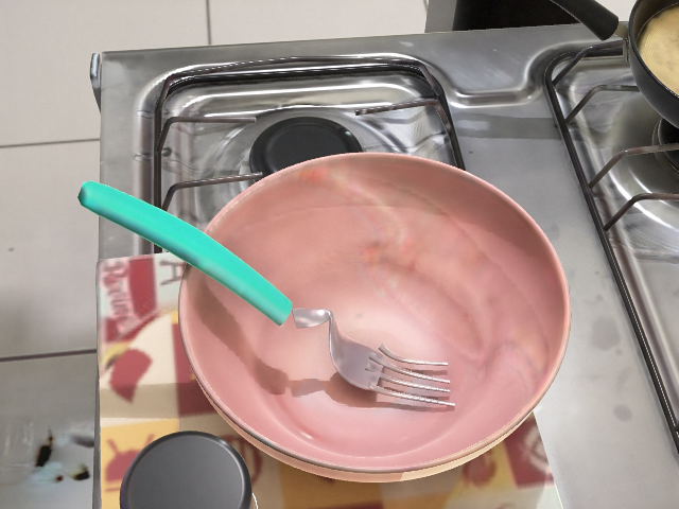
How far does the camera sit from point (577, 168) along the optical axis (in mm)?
570

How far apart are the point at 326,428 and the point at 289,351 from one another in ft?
0.142

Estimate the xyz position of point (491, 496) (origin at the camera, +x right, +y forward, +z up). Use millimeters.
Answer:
(66, 411, -105)

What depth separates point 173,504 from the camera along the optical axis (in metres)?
0.285

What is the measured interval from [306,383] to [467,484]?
0.085 m

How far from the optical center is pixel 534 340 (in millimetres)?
406

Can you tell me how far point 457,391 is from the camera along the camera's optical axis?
43.0cm

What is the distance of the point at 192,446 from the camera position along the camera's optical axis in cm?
29.6

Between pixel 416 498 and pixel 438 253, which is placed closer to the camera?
pixel 416 498

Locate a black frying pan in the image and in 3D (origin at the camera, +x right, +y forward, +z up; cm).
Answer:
(607, 28), at (15.5, 54.7, 13.1)

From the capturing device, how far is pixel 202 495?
287mm

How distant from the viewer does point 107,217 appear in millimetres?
377

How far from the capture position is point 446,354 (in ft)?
1.458

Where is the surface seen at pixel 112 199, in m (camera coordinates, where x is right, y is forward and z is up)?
(-0.090, 0.378, 0.022)

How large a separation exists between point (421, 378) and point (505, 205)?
0.087 metres

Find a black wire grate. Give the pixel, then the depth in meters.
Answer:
(643,344), 0.499 meters

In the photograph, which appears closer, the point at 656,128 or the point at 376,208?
the point at 376,208

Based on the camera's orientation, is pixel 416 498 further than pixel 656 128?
No

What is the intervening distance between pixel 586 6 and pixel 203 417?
0.316m
